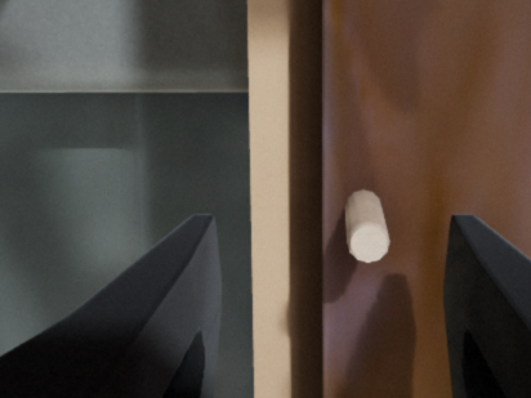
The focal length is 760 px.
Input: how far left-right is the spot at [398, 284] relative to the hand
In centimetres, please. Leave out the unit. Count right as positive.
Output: 1.1
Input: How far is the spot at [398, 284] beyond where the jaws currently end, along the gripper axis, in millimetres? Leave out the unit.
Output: 14
